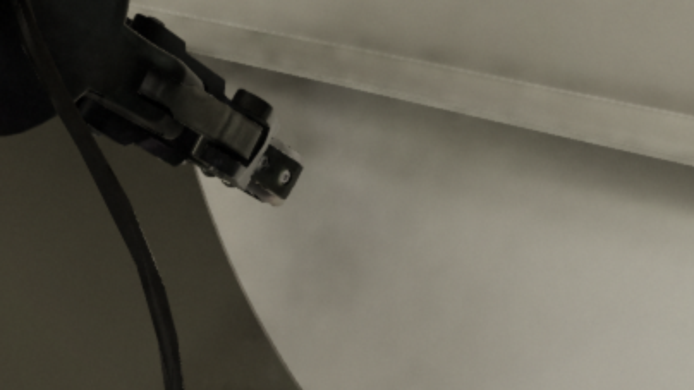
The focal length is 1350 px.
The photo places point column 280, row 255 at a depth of 523 millimetres.
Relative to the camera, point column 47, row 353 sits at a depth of 1646 millimetres.
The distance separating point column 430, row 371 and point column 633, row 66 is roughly 125 millimetres.
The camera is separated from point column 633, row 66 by 459 millimetres.
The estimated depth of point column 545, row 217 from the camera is 463 millimetres.
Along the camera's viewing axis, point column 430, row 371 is 467 millimetres out.
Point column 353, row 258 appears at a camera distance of 503 millimetres.
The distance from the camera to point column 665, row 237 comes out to 436 millimetres.
